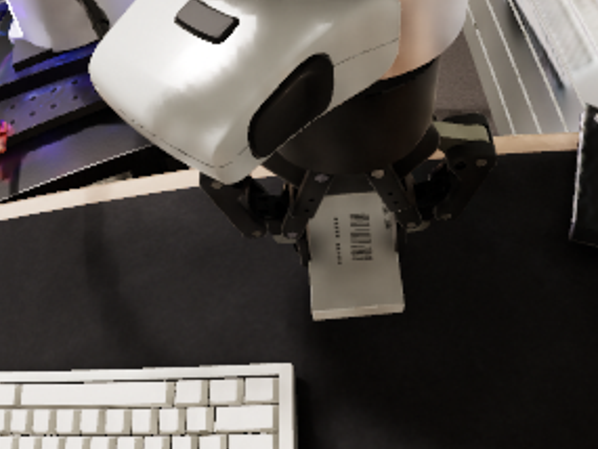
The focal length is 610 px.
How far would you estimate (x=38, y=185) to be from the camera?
0.582 m

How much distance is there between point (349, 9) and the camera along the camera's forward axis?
15.5 centimetres

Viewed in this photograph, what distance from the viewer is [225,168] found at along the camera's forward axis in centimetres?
16.0

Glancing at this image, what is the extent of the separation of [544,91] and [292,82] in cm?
86.6

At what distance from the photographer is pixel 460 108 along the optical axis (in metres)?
1.543

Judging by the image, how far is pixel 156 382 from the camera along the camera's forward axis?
1.269 ft

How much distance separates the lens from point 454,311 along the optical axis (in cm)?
41.8

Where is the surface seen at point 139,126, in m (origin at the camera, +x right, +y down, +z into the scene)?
(-0.046, -0.028, 0.172)

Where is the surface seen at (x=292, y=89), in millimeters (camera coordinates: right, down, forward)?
(-2, -36, 161)

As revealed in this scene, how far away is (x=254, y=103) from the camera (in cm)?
15.4

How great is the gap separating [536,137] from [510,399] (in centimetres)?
24.5

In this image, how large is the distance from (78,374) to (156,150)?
0.260 meters

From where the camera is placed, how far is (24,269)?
48.2 centimetres

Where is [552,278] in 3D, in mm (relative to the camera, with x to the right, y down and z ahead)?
(188, 38, 423)

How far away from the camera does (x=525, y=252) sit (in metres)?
0.438
